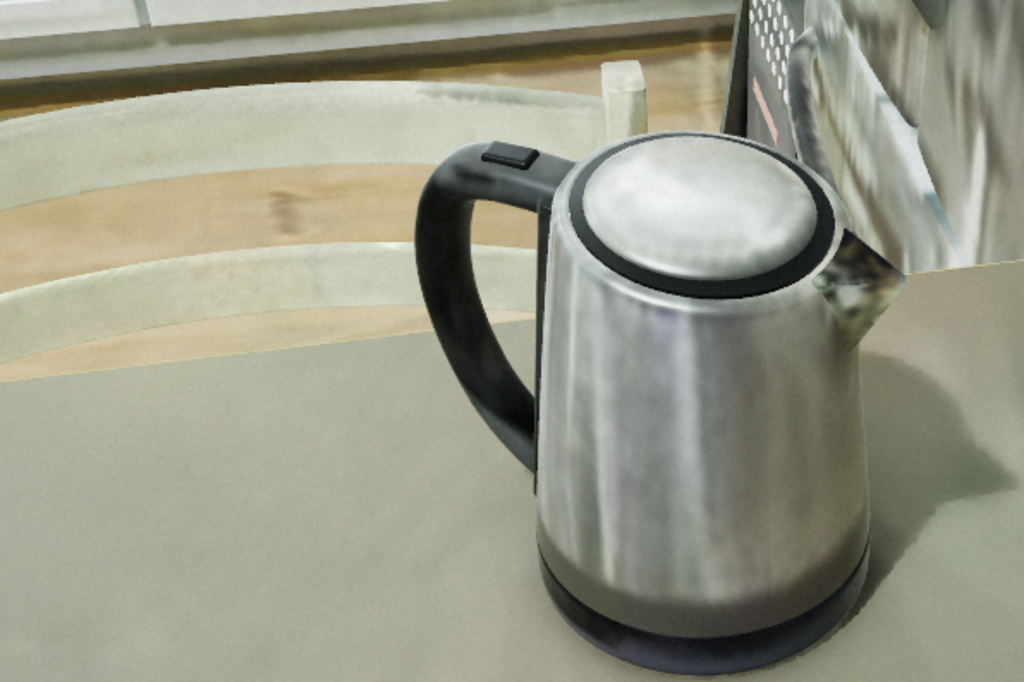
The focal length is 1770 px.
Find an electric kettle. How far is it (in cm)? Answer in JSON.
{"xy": [705, 437], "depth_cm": 63.4}
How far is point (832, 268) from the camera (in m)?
0.624
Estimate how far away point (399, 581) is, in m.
0.747
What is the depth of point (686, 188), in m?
0.633
